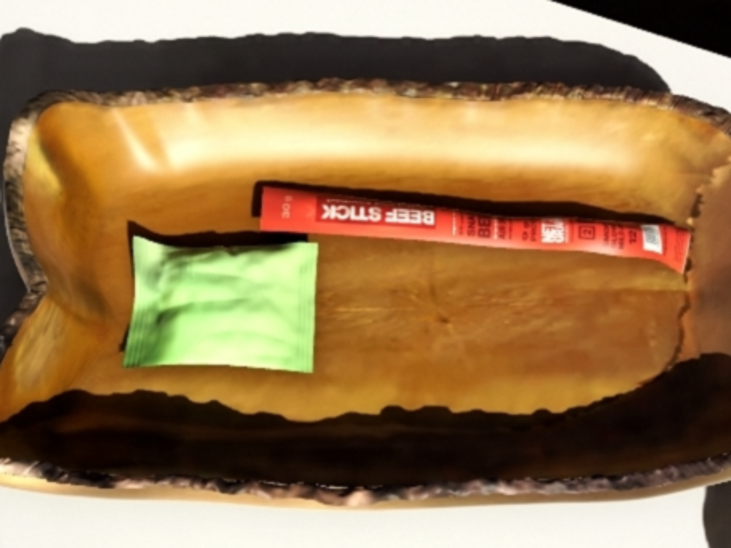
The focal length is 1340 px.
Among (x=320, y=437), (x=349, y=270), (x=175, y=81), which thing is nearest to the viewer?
(x=320, y=437)

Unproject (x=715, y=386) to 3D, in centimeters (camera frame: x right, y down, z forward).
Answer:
(19.4, 6.2, 73.4)

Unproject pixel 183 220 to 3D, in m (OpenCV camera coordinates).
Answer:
(-0.103, -0.030, 0.765)

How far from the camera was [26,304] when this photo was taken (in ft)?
2.191

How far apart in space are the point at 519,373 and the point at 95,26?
35.4 cm

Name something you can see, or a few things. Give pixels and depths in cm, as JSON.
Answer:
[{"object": "green packet", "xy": [217, 309], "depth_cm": 71.3}, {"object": "red packet", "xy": [453, 222], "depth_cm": 75.9}]

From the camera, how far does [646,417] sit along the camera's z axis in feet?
2.380

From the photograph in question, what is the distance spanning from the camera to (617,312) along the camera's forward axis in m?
0.756

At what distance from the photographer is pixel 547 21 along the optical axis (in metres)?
0.889

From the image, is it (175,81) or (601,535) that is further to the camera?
(175,81)

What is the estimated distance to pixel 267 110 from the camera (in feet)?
2.549

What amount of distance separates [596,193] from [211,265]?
0.238 meters

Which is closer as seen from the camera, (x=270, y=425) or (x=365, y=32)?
(x=270, y=425)

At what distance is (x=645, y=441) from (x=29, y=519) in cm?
32.8

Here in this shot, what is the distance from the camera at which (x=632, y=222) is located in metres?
0.781

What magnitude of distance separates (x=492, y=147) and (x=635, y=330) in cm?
13.9

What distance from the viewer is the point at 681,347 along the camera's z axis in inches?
29.52

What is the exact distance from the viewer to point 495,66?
0.866m
